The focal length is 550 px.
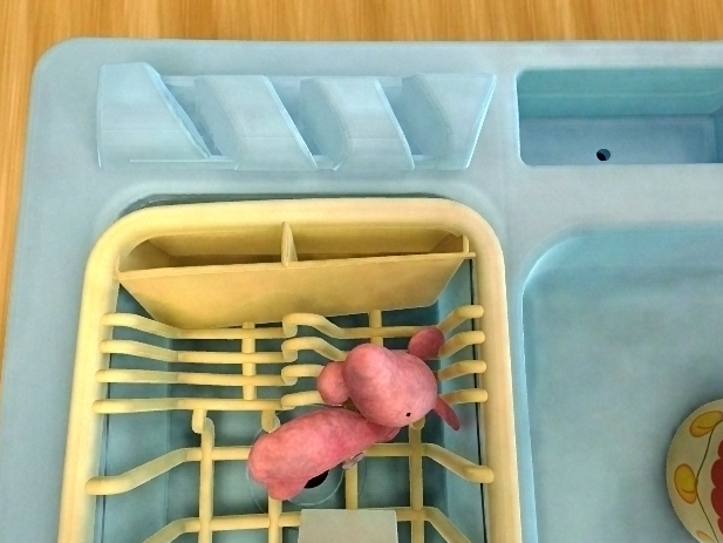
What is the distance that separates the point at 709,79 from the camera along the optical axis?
200mm

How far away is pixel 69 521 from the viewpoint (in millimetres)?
156

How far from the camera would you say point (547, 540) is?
21.8cm

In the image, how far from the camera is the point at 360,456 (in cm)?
19.3

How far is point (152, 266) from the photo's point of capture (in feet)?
0.64

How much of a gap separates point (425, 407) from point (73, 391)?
0.350 feet

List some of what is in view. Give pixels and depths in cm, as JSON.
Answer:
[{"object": "yellow dish rack", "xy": [196, 294], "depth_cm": 18.3}, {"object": "pink toy animal", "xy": [391, 395], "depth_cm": 17.2}]

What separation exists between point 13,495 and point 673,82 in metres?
0.26

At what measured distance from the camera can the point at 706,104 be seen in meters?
0.22

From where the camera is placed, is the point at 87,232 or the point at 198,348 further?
the point at 198,348

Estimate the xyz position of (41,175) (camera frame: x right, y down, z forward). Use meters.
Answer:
(-0.104, -0.031, 0.180)

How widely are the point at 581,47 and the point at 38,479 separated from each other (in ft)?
0.73

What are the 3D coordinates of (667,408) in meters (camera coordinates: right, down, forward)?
(0.126, 0.056, 0.227)

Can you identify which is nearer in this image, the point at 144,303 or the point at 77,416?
the point at 77,416

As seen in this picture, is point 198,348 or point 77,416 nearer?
point 77,416

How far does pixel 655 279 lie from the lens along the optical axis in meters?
0.23

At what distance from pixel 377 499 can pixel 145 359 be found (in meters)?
0.10

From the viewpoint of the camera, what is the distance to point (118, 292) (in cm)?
18.1
